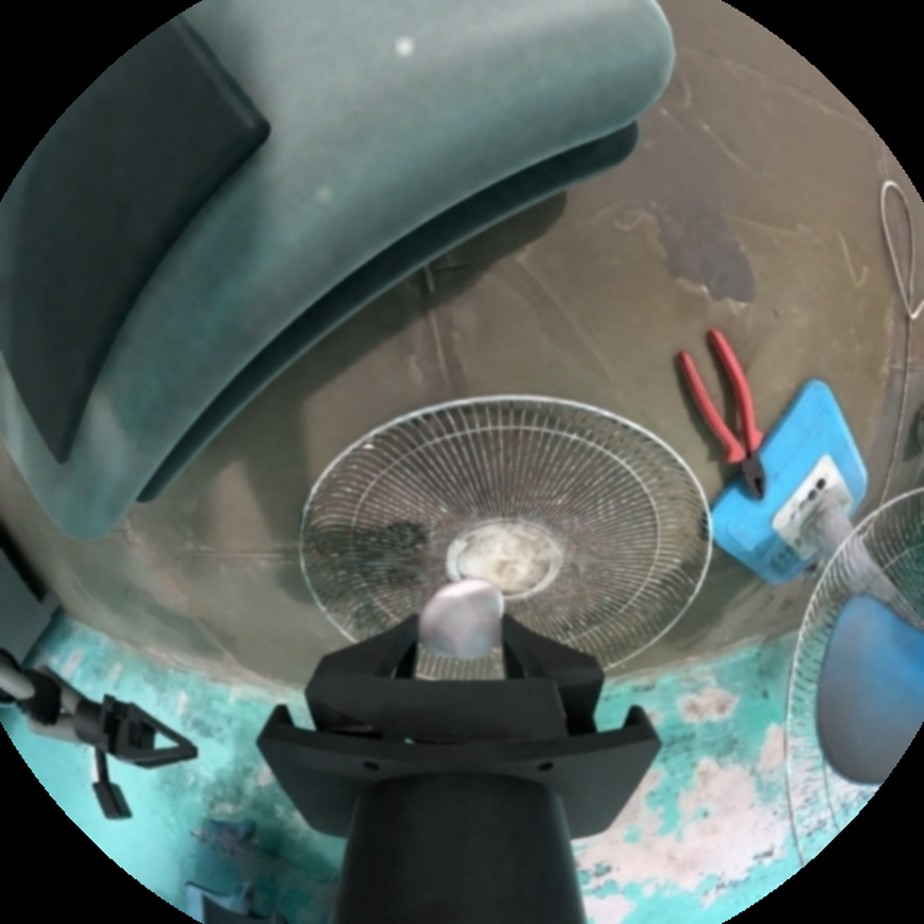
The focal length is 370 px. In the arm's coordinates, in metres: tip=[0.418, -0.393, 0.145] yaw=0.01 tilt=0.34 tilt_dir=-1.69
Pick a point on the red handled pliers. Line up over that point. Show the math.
Red handled pliers: at (747, 461)
Where the gripper would land: (470, 452)
Gap right in the picture ≈ 0.271 m
Gap up in the picture ≈ 0.015 m, ignoring height (the point only appears below the landing spot because of the viewpoint)
Picture right, in the arm's axes = (cos(yaw), sin(yaw)) = (cos(0.01), sin(0.01)) = (1.000, 0.010)
Picture up, in the arm's axes = (-sin(yaw), cos(yaw)) = (-0.010, 1.000)
Move = gap right * picture right + gap up * picture up = 0.271 * (1.000, 0.010) + 0.015 * (-0.010, 1.000) = (0.271, 0.018) m
Goal = tip + move = (0.418, -0.393) + (0.271, 0.018) = (0.689, -0.375) m
Distance to move = sqrt(0.271^2 + 0.018^2) = 0.272 m
Lined up before moving (within 0.02 m)? 0.272 >= 0.02, so no
